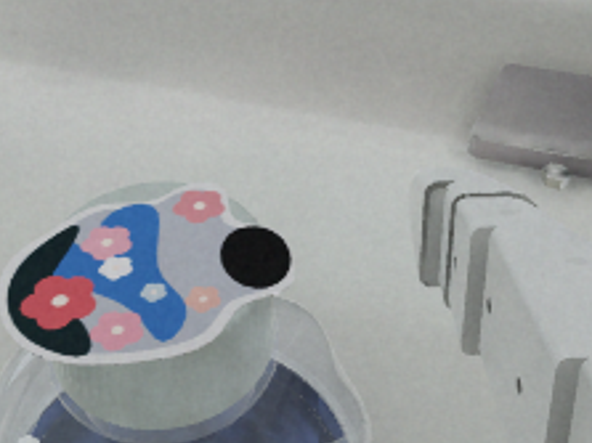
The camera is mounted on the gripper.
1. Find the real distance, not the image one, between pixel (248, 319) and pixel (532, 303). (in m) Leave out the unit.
0.045
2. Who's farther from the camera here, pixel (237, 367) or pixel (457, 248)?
pixel (237, 367)
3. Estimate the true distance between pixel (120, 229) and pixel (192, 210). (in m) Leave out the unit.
0.010
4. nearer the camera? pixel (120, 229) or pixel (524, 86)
pixel (120, 229)
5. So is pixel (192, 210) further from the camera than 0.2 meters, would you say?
no
